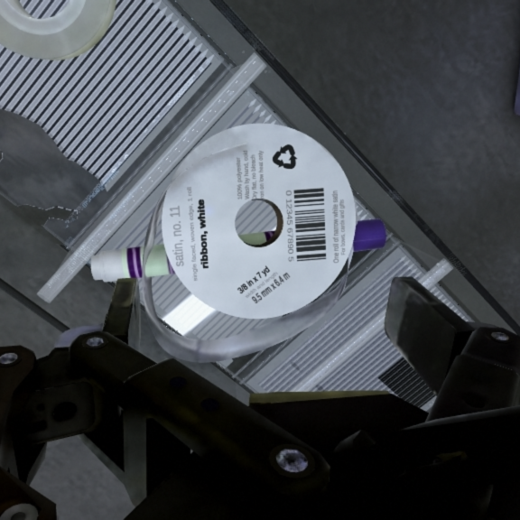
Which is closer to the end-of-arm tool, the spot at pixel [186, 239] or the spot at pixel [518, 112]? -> The spot at pixel [186, 239]
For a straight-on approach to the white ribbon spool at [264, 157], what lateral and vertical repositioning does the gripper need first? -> 0.7 cm right and 4.0 cm up
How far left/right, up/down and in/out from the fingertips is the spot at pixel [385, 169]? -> 7.0 cm right, 3.0 cm up and 6.5 cm forward
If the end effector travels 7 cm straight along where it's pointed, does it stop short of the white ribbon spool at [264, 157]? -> No
